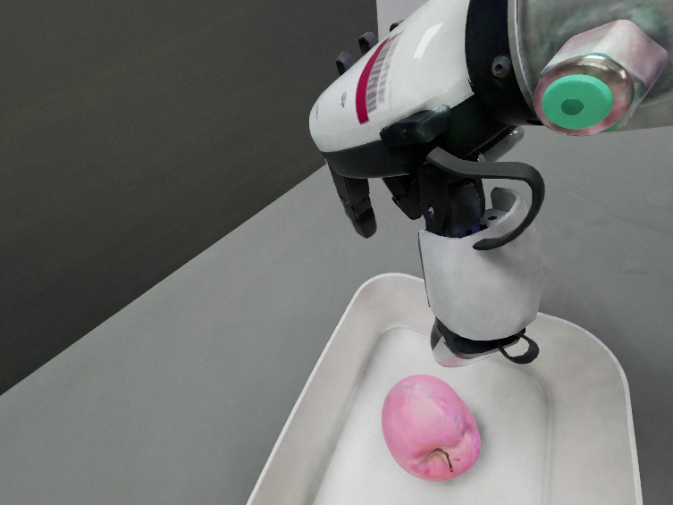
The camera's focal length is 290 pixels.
Question: Is the pink peach at x=431, y=435 in front of the surface at x=46, y=298, as seen from the camera?
A: Yes
B: No
Answer: A: Yes

Question: Is the surface at x=508, y=303 nearer to the point the photo was taken from than the surface at x=281, y=15?
A: Yes
B: No
Answer: A: Yes

Question: Are the camera and the surface at x=454, y=102 separated by more than 17cm?
A: No
B: Yes
Answer: A: No

Question: Is the distance from the camera to the surface at x=171, y=77 greater than the distance to the surface at x=73, y=441?
A: No
B: Yes
Answer: B: Yes

Question: For this image, determine the depth of the surface at x=374, y=32.
A: 63.5cm
B: 132.7cm
C: 277.1cm
D: 30.4cm
Answer: B: 132.7cm

Question: I'd like to know the distance between the pink peach at x=431, y=435 and the surface at x=374, y=32.
A: 75.0cm
B: 159.9cm
Answer: B: 159.9cm

